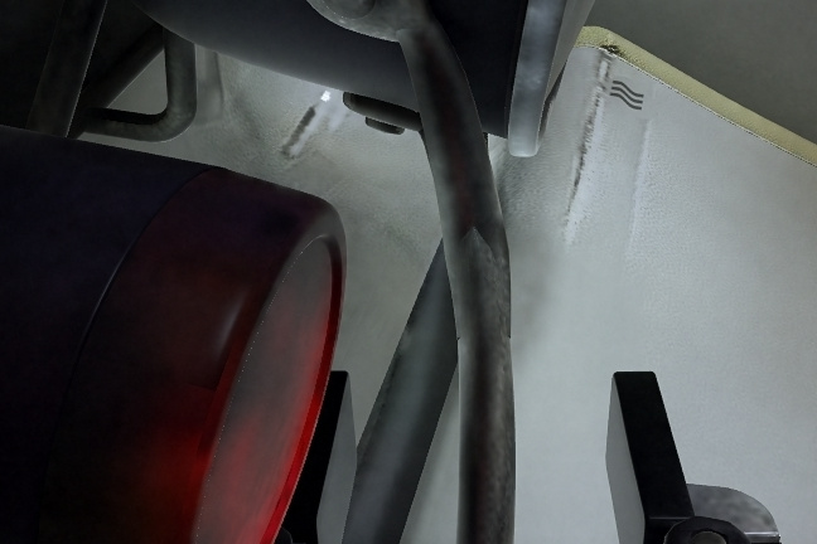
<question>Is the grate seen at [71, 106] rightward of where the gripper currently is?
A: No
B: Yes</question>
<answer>A</answer>
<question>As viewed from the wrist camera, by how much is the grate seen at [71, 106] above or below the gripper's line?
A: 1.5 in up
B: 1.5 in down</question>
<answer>A</answer>
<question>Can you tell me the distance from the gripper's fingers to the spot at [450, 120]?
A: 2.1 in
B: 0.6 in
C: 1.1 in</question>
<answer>A</answer>
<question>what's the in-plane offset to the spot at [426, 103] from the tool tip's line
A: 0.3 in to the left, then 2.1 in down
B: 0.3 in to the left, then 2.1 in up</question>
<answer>B</answer>
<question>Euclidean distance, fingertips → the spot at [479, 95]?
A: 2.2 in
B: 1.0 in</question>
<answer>A</answer>
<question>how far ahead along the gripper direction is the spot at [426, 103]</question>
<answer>0.3 in</answer>
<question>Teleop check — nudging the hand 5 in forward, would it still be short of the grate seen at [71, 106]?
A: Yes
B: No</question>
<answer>B</answer>
